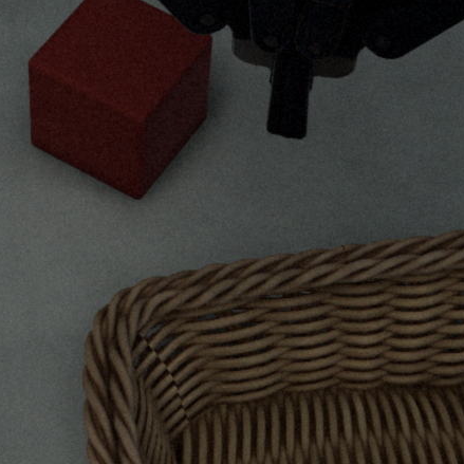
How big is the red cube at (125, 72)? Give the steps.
Real size ≈ 6.8 cm
Edge pixels: (76, 168), (159, 9)
Size in pixels = sqrt((159 - 76)^2 + (168 - 9)^2) = 179 px
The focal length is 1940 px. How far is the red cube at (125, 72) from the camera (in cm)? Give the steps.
Depth = focal length * real size / size in pixels = 1940 * 6.8 / 179 = 73.7 cm
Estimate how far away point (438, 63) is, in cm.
78.5
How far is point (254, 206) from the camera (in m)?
0.73
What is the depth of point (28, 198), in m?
0.73
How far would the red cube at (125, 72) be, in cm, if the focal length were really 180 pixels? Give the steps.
Depth = focal length * real size / size in pixels = 180 * 6.8 / 179 = 6.8 cm
